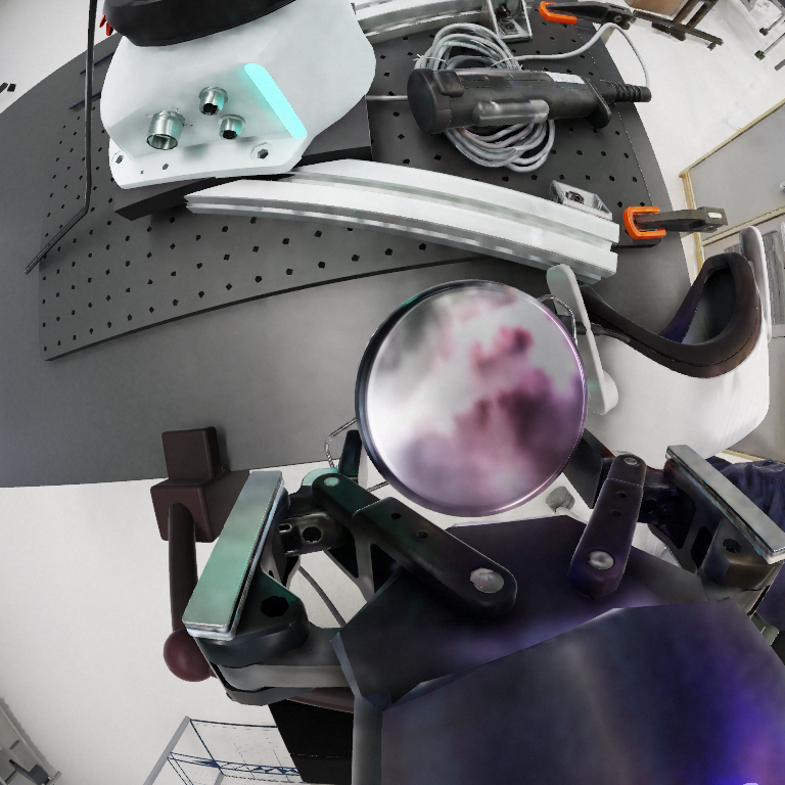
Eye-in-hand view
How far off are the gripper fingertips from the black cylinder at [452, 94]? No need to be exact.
22 cm
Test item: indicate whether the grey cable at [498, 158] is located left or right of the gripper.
right
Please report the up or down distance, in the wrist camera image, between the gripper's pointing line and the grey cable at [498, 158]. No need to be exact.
16 cm up
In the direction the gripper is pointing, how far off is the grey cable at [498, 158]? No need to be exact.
15 cm
